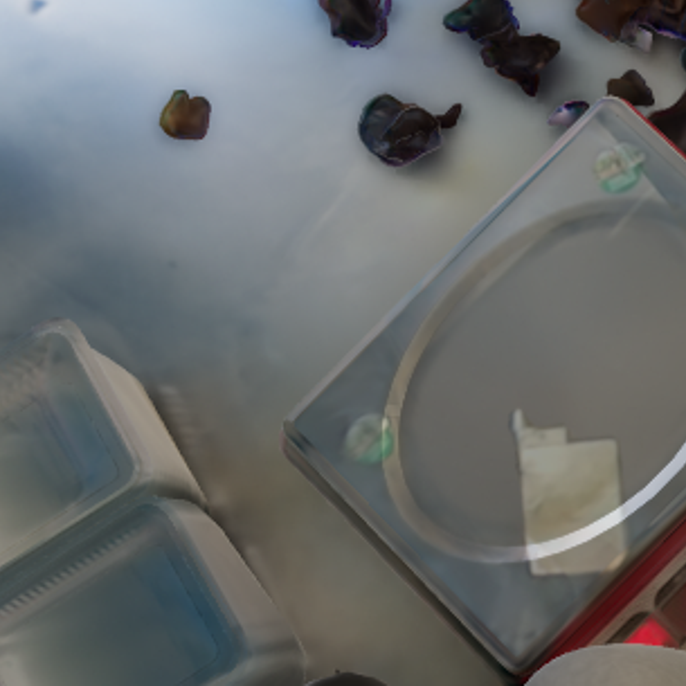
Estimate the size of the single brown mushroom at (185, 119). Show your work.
Actual size: about 3.3 cm
Edge pixels: (185, 90), (185, 139)
Size in the image = 139 - 90 = 49 px
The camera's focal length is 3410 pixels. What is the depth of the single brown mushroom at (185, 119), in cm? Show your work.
Distance = focal length * actual size / size in the image = 3410 * 3.3 / 49 = 229.7 cm
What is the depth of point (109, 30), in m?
2.34
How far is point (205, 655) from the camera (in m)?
2.08
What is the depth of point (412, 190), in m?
2.24
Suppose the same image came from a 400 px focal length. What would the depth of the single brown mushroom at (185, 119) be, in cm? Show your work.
Distance = focal length * actual size / size in the image = 400 * 3.3 / 49 = 26.9 cm
